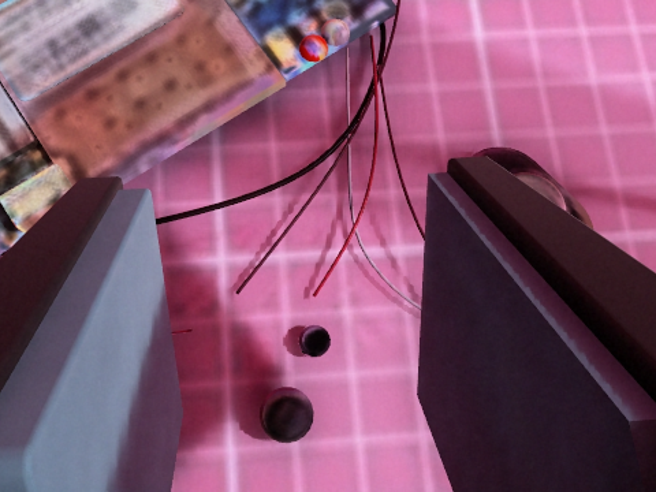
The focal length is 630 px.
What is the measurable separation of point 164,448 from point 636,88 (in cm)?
10.4

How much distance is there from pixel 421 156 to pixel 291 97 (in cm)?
2.5

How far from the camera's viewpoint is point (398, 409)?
99 mm

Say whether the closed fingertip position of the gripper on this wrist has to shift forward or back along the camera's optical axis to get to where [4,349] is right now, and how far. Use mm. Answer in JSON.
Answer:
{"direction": "back", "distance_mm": 35}

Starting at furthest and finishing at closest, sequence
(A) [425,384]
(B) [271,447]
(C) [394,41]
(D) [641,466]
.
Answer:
1. (C) [394,41]
2. (B) [271,447]
3. (A) [425,384]
4. (D) [641,466]

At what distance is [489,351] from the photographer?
49 millimetres

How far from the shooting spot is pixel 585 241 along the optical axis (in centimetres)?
4.6

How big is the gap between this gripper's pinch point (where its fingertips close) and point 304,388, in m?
0.033

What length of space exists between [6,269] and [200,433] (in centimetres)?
5.9

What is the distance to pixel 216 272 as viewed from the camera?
103 mm

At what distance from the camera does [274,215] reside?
0.347ft

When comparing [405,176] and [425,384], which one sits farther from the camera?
[405,176]

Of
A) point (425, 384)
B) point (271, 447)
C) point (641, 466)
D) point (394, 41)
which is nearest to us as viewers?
point (641, 466)

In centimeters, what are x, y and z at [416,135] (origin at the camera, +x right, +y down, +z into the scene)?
(1.5, -1.9, 11.2)

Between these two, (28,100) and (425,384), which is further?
(28,100)

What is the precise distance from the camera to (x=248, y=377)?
9.9cm

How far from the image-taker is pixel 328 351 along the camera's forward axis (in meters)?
0.101

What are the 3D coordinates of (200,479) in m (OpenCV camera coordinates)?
(-0.019, 0.035, 0.094)

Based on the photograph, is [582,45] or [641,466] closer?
[641,466]

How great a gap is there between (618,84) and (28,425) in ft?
0.383

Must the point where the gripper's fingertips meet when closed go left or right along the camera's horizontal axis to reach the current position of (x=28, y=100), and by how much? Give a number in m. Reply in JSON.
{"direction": "left", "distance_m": 0.045}

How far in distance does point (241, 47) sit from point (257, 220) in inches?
1.17

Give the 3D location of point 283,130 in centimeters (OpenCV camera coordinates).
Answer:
(-0.8, -2.0, 11.0)

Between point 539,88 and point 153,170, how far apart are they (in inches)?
2.78

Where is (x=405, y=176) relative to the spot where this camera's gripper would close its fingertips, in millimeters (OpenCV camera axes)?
(17, -18, 40)

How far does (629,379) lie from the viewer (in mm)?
33

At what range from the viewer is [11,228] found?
0.319ft
